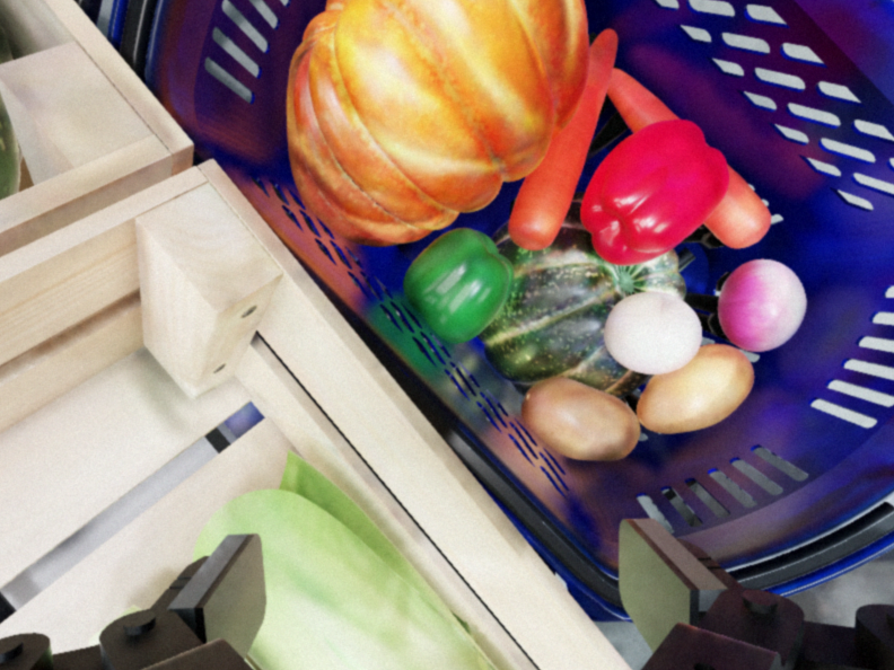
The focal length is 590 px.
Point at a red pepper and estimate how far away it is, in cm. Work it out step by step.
Location: (627, 229)
Edge pixels: (613, 149), (688, 236)
Span in pixels = √((688 - 613)² + (236 - 149)²) = 115 px
Physical span ≈ 7.7 cm
Distance from the camera = focal length · physical span / span in pixels = 590 · 7.7 / 115 = 39.5 cm
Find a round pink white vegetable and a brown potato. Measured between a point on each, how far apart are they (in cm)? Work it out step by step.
Round pink white vegetable: at (756, 310), depth ≈ 40.1 cm
Brown potato: at (683, 410), depth ≈ 40.8 cm
Difference in the image plane ≈ 8.2 cm
Depth difference = 40.8 - 40.1 = 0.7 cm
Straight-line distance = √(difference in the image plane² + depth difference²) = √(8.2² + 0.7²) = 8.2 cm
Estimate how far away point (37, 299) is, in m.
0.189
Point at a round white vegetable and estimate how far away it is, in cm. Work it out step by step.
Location: (660, 342)
Edge pixels: (653, 292), (653, 374)
Span in pixels = 374 - 292 = 82 px
Physical span ≈ 5.7 cm
Distance from the camera = focal length · physical span / span in pixels = 590 · 5.7 / 82 = 41.0 cm
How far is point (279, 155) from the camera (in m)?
0.427
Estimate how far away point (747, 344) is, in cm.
41.8
